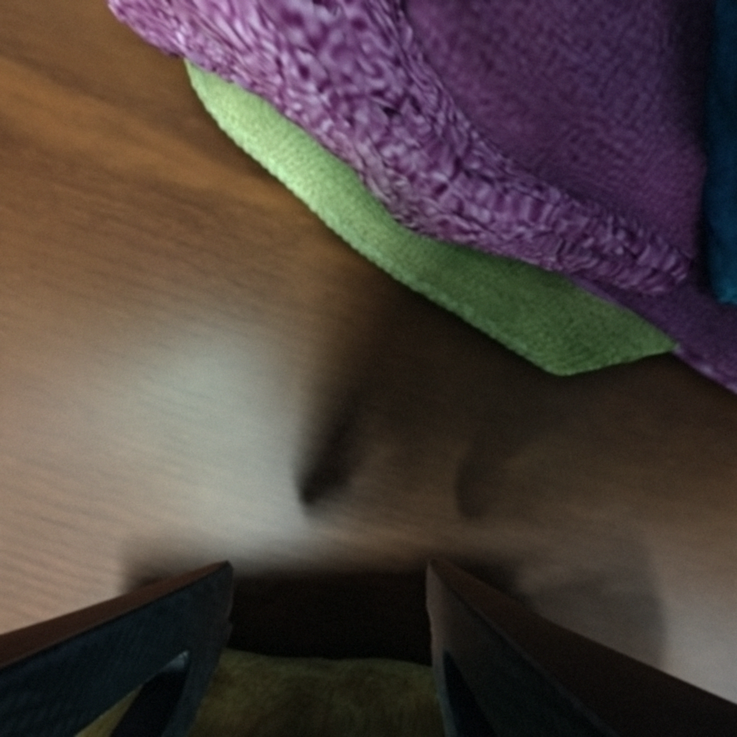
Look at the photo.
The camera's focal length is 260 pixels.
the spot at pixel (107,108) camera distance: 7 cm
the spot at pixel (21,389) camera distance: 8 cm
the spot at pixel (391,433) camera distance: 8 cm
